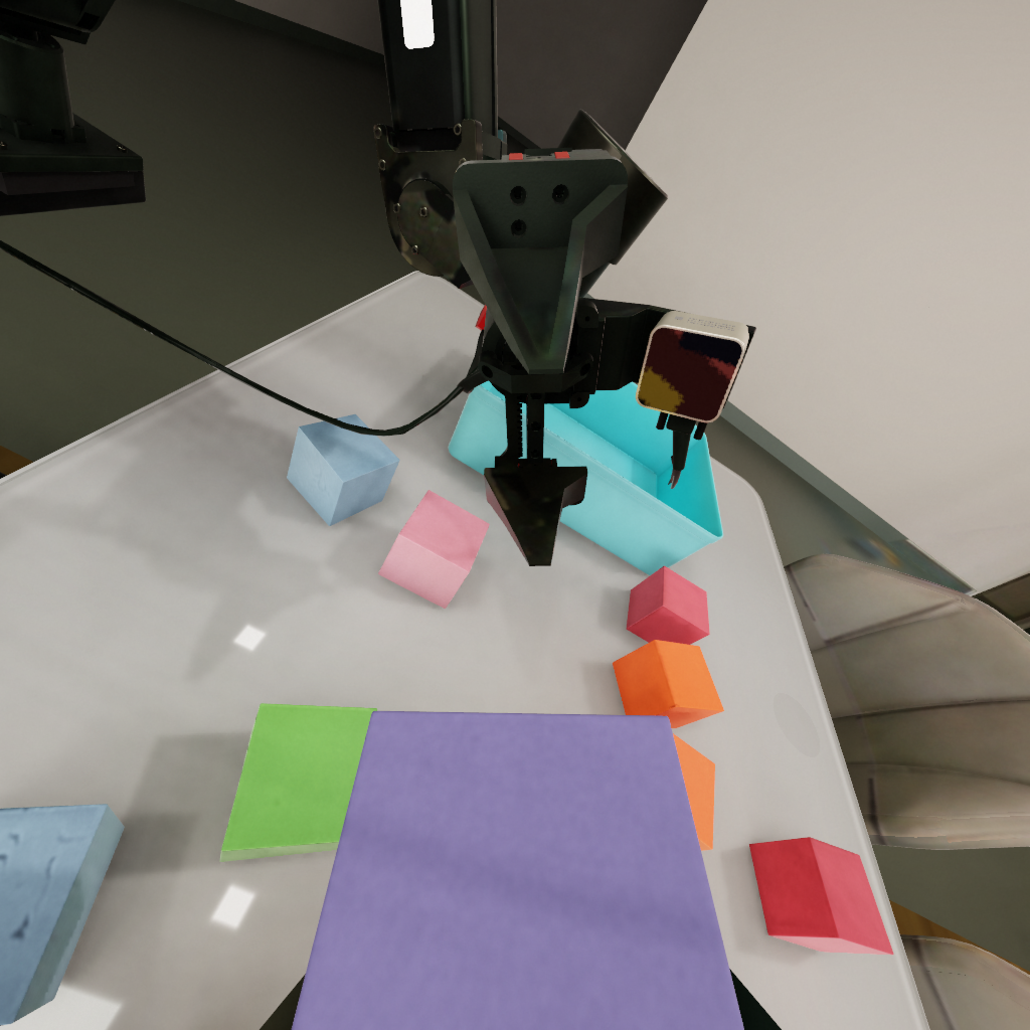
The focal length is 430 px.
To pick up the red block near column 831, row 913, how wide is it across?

83 mm

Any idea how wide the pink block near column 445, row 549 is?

60 mm

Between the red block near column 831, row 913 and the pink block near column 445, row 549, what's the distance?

380 mm

